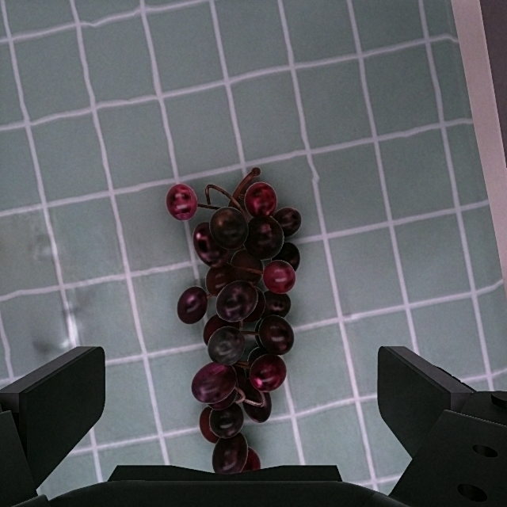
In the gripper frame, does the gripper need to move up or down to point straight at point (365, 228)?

Move up.

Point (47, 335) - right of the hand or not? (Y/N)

N

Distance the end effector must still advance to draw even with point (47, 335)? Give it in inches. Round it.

3 in along the approach axis.

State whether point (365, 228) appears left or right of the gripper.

Hmm, right.

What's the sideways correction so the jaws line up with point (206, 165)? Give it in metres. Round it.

Roughly 0.02 m left for point (206, 165).

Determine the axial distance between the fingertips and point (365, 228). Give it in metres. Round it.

0.08 m along the approach axis.

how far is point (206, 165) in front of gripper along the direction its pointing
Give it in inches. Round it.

Around 3 in forward.

